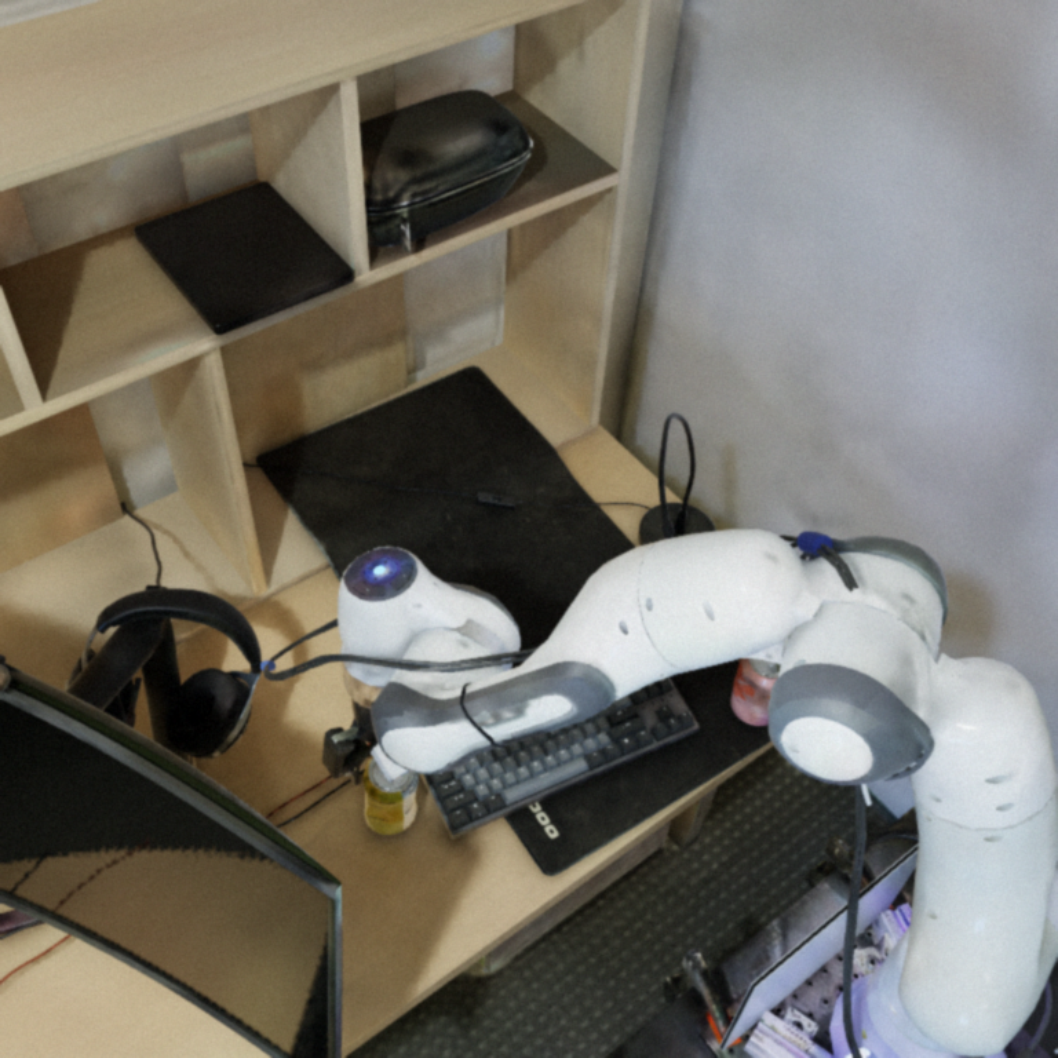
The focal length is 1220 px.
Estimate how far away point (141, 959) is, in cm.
123.6
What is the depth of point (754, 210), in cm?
193.9
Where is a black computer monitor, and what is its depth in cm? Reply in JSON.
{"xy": [146, 825], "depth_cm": 101.8}
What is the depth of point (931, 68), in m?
1.56
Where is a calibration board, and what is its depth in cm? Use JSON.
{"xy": [769, 987], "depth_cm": 126.2}
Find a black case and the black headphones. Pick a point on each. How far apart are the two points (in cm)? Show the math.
Black case: pixel (445, 172), depth ≈ 140.4 cm
Black headphones: pixel (200, 712), depth ≈ 143.7 cm
Offset across the image ≈ 69.3 cm
Depth offset = 143.7 - 140.4 = 3.3 cm
Distance = √(offset across the image² + depth offset²) = √(69.3² + 3.3²) = 69.4 cm
